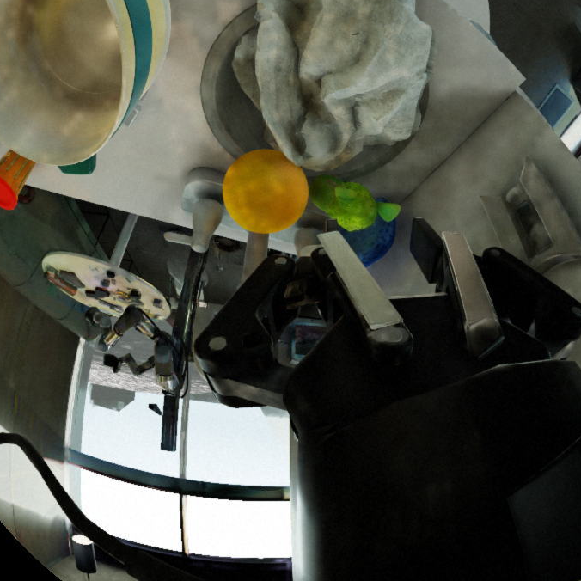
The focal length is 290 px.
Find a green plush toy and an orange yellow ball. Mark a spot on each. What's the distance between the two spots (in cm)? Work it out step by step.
Green plush toy: at (355, 215), depth ≈ 20.7 cm
Orange yellow ball: at (270, 186), depth ≈ 18.2 cm
Gap across the image ≈ 6.0 cm
Depth gap = 20.7 - 18.2 = 2.5 cm
Total distance = √(gap across the image² + depth gap²) = √(6.0² + 2.5²) = 6.5 cm
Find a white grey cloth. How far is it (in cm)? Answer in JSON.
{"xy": [374, 58], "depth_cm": 11.8}
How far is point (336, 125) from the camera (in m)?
0.175
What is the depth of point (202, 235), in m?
0.221
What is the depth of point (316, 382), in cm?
6.7
